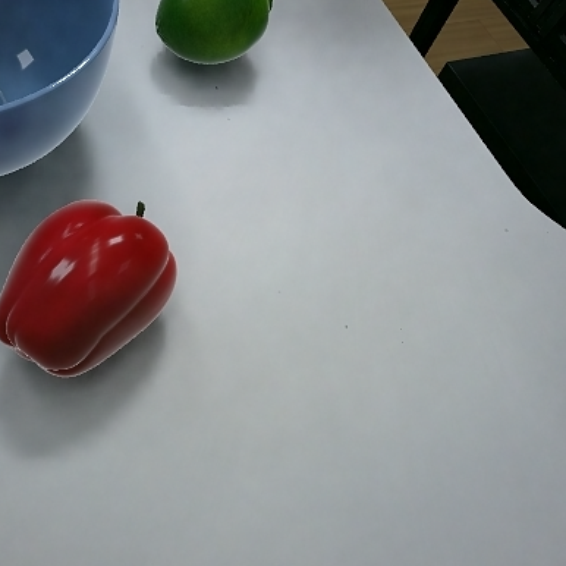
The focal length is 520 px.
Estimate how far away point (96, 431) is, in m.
0.275
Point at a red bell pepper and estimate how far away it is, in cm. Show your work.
Position in the image: (109, 260)
Edges: (5, 345), (155, 225)
Apparent size = sqrt((155 - 5)^2 + (345 - 225)^2) = 192 px
Actual size ≈ 8.8 cm
Distance = focal length * actual size / apparent size = 520 * 8.8 / 192 = 23.8 cm
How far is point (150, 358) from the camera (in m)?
0.300
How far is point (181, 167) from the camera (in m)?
0.363
